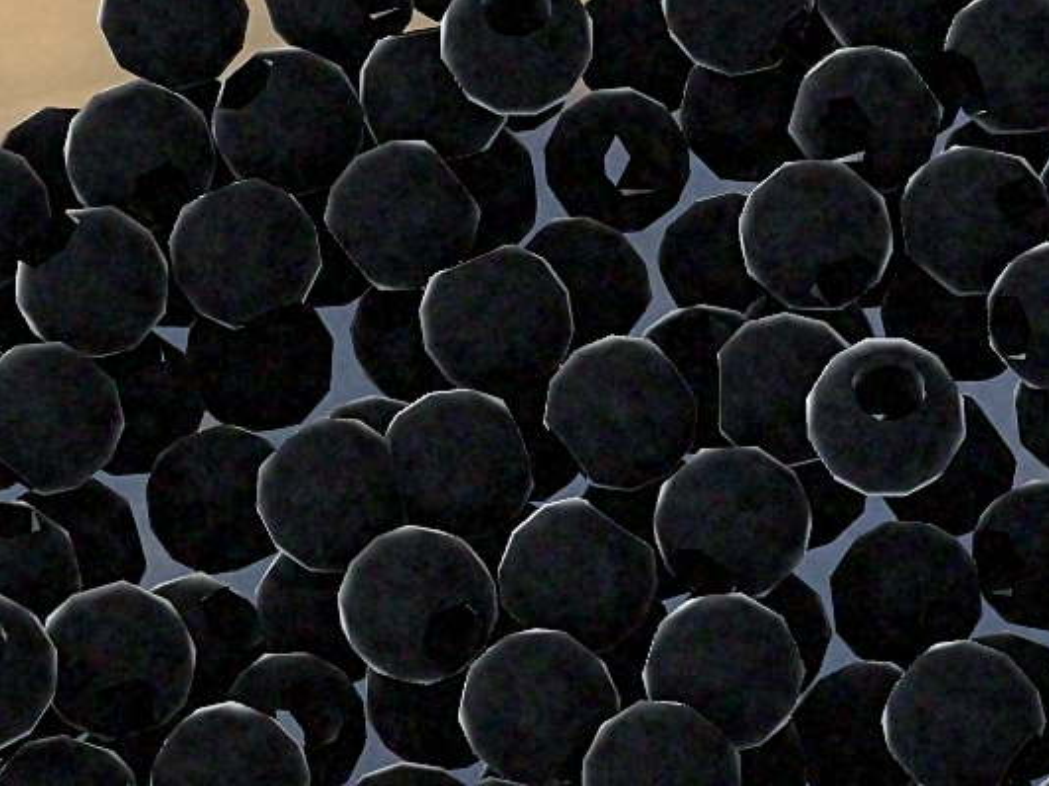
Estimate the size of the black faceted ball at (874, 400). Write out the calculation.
Actual size ≈ 1.4 cm
Opposite edges: (842, 351), (930, 483)
Size in the image = sqrt((930 - 842)^2 + (483 - 351)^2) = 159 px
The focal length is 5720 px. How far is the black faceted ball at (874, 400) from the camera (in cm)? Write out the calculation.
Depth = focal length * actual size / size in the image = 5720 * 1.4 / 159 = 50.4 cm
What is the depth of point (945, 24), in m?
0.548
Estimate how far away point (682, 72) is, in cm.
56.2
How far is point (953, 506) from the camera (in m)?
0.534
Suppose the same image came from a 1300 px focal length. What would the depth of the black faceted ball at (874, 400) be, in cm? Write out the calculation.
Depth = focal length * actual size / size in the image = 1300 * 1.4 / 159 = 11.4 cm
